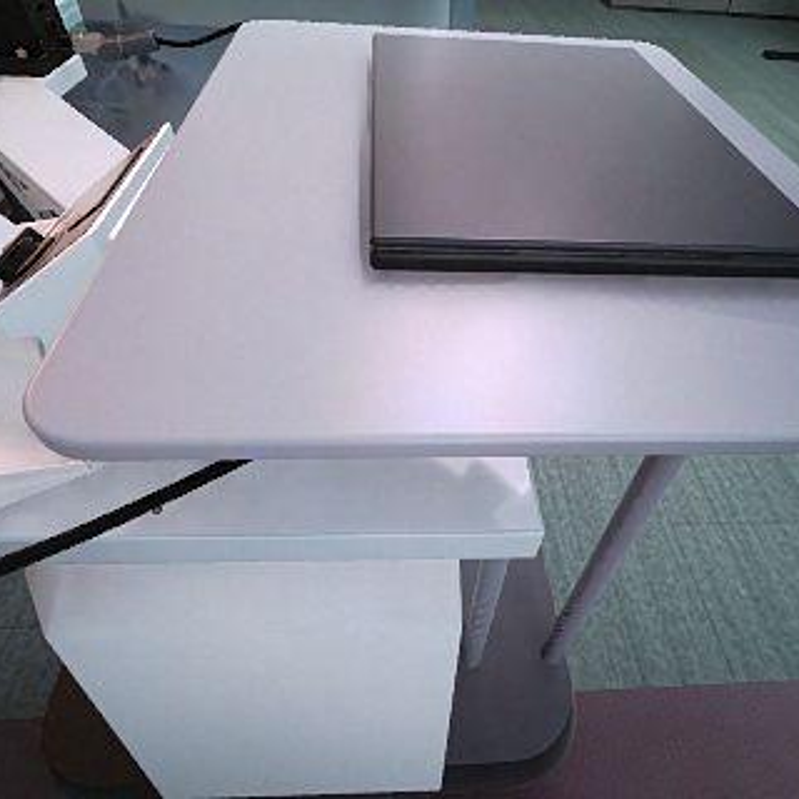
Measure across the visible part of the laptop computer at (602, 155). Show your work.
Real size ≈ 22.8 cm
Edge pixels: (369, 151), (748, 159)
Size in pixels = √((748 − 369)² + (159 − 151)²) = 379 px
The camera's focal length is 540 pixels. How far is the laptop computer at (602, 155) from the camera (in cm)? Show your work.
Depth = focal length × real size ÷ size in pixels = 540 × 22.8 ÷ 379 = 32.5 cm
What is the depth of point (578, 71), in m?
0.421
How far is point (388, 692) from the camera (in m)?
0.476
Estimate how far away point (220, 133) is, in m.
0.349
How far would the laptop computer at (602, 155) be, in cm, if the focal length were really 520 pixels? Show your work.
Depth = focal length × real size ÷ size in pixels = 520 × 22.8 ÷ 379 = 31.3 cm
